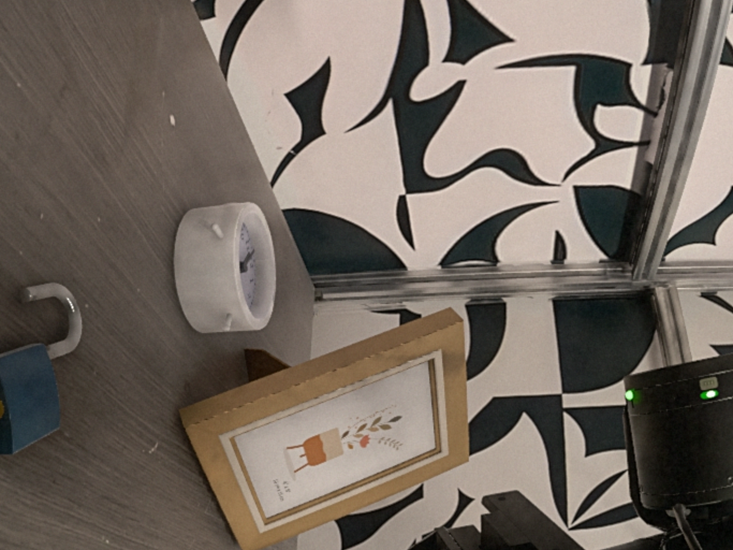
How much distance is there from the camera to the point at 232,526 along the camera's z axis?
43.6cm

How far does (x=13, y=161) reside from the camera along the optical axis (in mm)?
249

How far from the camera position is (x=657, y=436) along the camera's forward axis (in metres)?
0.226

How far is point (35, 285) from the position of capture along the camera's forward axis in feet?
0.857

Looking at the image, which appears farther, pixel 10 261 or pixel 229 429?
pixel 229 429

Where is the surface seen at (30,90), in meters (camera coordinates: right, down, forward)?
(-0.148, -0.086, 0.262)

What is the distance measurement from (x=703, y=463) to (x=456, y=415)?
27.4 centimetres

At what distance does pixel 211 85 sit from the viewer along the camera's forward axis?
49.3cm

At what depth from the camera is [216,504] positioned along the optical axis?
438 mm

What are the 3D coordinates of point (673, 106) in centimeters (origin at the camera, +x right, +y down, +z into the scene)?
(29.0, -16.5, 56.7)

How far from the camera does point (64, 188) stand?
0.288 metres

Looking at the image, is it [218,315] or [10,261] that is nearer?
[10,261]

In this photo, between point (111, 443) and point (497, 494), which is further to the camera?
point (111, 443)

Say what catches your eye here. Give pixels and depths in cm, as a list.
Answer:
- blue padlock (29,371): 23.1 cm
- white round clock (223,243): 39.8 cm

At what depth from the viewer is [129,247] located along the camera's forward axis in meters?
0.349

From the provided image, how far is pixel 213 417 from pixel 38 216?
0.567ft

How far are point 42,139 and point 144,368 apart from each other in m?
0.146

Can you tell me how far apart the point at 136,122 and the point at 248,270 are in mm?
137
